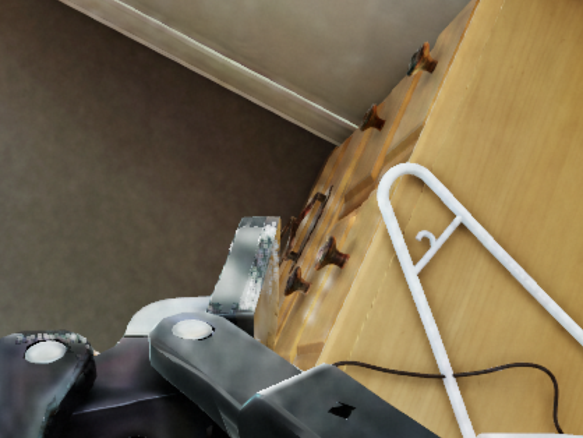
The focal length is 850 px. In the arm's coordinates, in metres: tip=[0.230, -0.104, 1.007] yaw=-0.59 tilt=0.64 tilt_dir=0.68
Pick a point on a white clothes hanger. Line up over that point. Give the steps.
White clothes hanger: at (430, 321)
Going straight down, the gripper lands at: (181, 354)
Error right in the picture: about 0.113 m
Error up in the picture: about 0.007 m
Picture right, in the arm's axes = (cos(yaw), sin(yaw)) = (cos(-0.59), sin(-0.59)) = (0.831, -0.556)
Picture up, in the arm's axes = (-sin(yaw), cos(yaw)) = (0.556, 0.831)
Move = error right * picture right + error up * picture up = 0.113 * (0.831, -0.556) + 0.007 * (0.556, 0.831) = (0.098, -0.057) m
Target = tip + move = (0.230, -0.104) + (0.098, -0.057) = (0.328, -0.161) m
Distance to move = sqrt(0.098^2 + (-0.057)^2) = 0.113 m
Lined up to begin with (within 0.02 m)? 0.113 >= 0.02, so no
